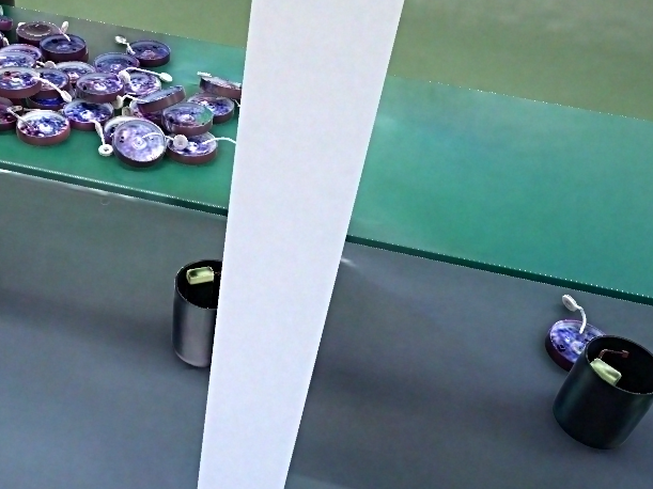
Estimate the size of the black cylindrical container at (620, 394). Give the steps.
Physical size: about 9.3 cm
Edges: (573, 439), (640, 344)
Size in pixels = sqrt((640 - 573)^2 + (439 - 344)^2) = 116 px
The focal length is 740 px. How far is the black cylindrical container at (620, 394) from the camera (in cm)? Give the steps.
Distance from the camera = focal length * physical size / size in pixels = 740 * 9.3 / 116 = 59.3 cm
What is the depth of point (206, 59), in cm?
105.8
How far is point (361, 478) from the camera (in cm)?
56.6
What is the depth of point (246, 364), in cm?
29.6
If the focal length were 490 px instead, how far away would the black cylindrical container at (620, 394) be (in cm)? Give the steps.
Distance from the camera = focal length * physical size / size in pixels = 490 * 9.3 / 116 = 39.3 cm
